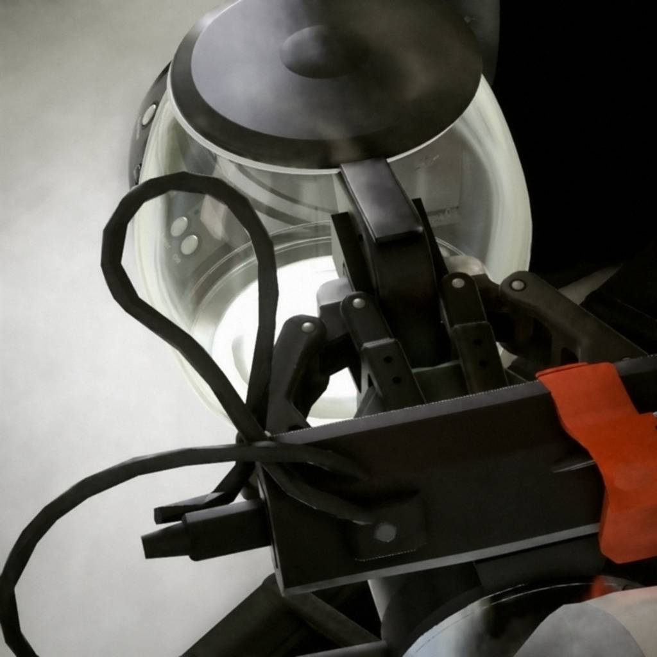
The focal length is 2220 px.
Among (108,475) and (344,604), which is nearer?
(108,475)

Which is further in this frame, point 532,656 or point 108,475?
point 108,475

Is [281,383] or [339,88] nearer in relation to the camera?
[281,383]

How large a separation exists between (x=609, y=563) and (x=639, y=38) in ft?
1.19

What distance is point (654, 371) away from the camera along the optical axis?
0.57m

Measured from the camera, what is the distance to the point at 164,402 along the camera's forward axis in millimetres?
956

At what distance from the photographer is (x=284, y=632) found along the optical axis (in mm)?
825

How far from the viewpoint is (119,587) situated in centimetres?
88.3

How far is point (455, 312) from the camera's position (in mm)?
707

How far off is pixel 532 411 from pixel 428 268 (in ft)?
0.51

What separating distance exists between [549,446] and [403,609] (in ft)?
0.28

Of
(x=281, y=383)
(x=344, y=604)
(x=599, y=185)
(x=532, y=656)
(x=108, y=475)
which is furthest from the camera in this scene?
(x=599, y=185)

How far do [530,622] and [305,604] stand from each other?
24.8 centimetres

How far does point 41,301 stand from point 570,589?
46.1cm

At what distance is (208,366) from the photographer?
553 millimetres

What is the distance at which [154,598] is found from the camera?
878 mm

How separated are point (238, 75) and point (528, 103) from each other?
0.596 ft

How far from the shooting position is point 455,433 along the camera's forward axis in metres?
0.56

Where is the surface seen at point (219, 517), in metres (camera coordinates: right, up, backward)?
(-0.028, -0.048, -0.565)

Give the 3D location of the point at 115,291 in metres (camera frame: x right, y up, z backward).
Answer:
(-0.054, 0.009, -0.557)

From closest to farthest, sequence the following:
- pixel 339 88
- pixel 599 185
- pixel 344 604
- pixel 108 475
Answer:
pixel 108 475 < pixel 339 88 < pixel 344 604 < pixel 599 185

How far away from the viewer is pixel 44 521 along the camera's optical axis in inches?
21.57

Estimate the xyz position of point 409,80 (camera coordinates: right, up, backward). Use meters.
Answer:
(0.028, 0.087, -0.776)
